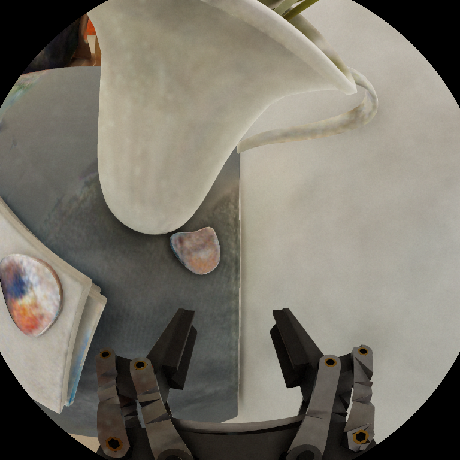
> Work out how far left or right the flat pinkish ornament is from the claw. Use inches. Use signs: + is left.
1.3
> Measure the gap from the fingertips to the spot at pixel column 199, row 242. Use inches.
4.3
> How much approach distance remains between the fingertips and the flat pinkish ornament in inches?
3.7
> Exercise: find the lateral displacement from the fingertips to the spot at pixel column 208, row 208. Use inches. Use signs: + is left.
1.2
> How far away from the viewer does the spot at pixel column 208, row 208 sit in inches?
8.9
